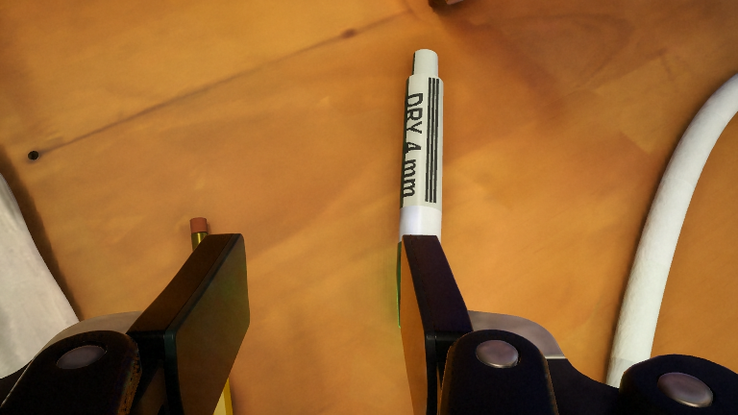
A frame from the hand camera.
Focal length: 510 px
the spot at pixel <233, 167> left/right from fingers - left by 5 cm
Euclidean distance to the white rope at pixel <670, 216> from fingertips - 19 cm
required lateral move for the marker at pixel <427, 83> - right
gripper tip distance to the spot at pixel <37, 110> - 17 cm
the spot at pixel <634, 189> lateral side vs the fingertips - right
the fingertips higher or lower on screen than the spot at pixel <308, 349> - higher
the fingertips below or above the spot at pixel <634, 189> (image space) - below
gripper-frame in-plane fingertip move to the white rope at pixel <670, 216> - right by 14 cm, down by 3 cm
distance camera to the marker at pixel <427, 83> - 22 cm
